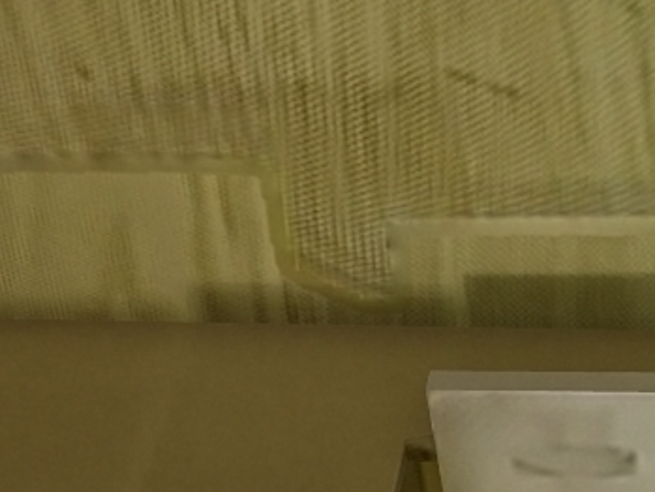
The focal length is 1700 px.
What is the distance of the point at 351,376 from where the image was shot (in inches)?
17.49

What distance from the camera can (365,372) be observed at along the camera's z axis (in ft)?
1.46

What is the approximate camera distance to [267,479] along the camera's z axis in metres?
0.42

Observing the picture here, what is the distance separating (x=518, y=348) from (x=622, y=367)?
0.092ft

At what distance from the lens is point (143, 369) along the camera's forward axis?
458 millimetres

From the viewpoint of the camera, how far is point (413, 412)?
1.411 feet

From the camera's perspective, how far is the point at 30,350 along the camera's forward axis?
0.47m

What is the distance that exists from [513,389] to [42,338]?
0.472 feet

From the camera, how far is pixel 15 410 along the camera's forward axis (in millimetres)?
451

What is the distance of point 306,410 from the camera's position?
43.6 cm

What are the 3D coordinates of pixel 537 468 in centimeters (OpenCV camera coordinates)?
(5.1, 5.4, 41.3)

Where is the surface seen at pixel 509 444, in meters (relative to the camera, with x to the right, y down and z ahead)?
(0.044, 0.048, 0.410)

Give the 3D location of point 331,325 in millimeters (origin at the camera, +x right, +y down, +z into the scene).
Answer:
(1, 22, 462)

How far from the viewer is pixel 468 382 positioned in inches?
15.91
